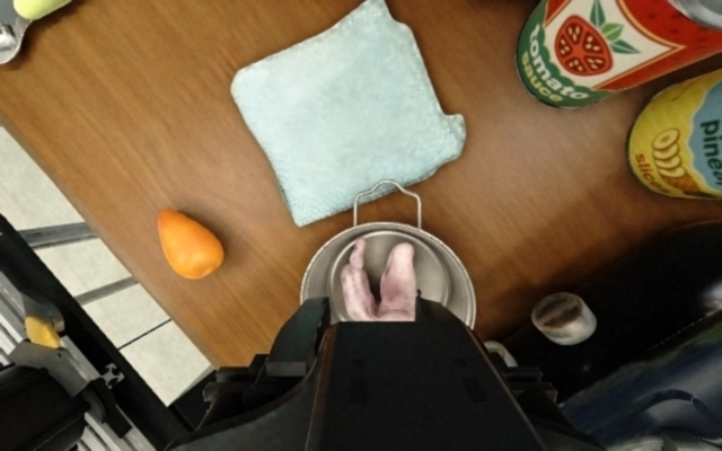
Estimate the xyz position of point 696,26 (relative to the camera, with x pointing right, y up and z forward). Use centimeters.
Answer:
(9.8, 5.8, 7.8)

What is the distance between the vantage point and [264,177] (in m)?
0.187

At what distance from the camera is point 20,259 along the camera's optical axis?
274mm

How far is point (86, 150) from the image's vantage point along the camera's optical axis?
0.202 meters

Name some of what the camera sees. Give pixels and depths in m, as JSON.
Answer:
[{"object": "light blue folded cloth", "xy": [319, 133], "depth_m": 0.168}, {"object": "pink toy animal", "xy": [358, 290], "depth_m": 0.170}, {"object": "orange toy carrot", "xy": [201, 255], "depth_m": 0.171}]

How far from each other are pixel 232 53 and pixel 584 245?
25.6 centimetres

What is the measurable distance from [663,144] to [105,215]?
1.181 ft

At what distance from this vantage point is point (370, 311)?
0.556ft

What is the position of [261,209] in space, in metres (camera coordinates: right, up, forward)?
(-0.071, 0.012, 0.191)

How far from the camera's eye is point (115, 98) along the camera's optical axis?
0.630 ft

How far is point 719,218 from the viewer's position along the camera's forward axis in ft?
0.504

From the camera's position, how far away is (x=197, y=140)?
0.189 m

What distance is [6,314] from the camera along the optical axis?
23.8 cm

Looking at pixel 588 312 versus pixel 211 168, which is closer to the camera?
pixel 588 312

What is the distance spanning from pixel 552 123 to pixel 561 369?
13.4cm

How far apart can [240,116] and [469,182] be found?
158 mm

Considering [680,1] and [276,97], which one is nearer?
[680,1]

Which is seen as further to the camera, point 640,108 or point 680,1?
point 640,108
